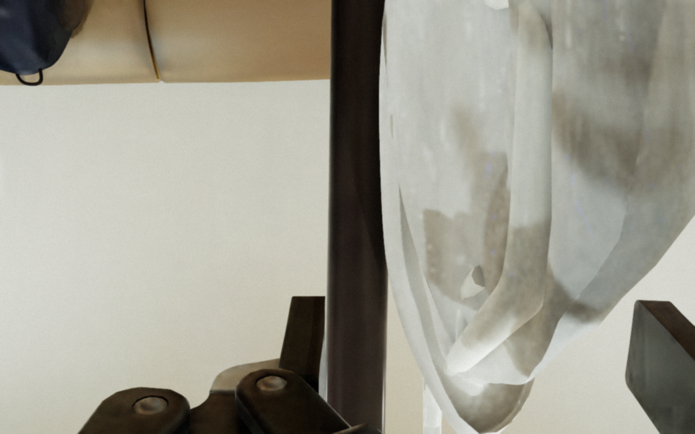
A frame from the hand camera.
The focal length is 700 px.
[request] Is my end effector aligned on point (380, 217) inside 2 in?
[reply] yep
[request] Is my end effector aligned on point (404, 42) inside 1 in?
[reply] nope
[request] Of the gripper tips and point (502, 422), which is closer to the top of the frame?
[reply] the gripper tips
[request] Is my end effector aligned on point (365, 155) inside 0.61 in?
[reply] nope
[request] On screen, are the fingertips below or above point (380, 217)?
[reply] below
